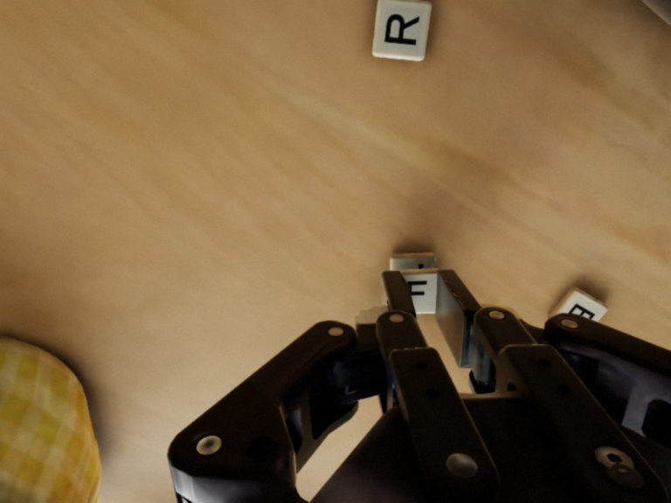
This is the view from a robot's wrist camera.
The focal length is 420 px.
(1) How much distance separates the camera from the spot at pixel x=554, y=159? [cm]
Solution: About 16.7 cm.
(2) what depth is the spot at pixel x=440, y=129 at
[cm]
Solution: Around 16.3 cm.
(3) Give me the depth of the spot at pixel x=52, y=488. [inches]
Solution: 6.5 in or so.
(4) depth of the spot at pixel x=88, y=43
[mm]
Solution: I'd say 152 mm.
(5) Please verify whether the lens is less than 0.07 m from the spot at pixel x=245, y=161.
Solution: no
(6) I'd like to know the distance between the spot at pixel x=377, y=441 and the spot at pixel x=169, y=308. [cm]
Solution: Estimated: 13.1 cm.
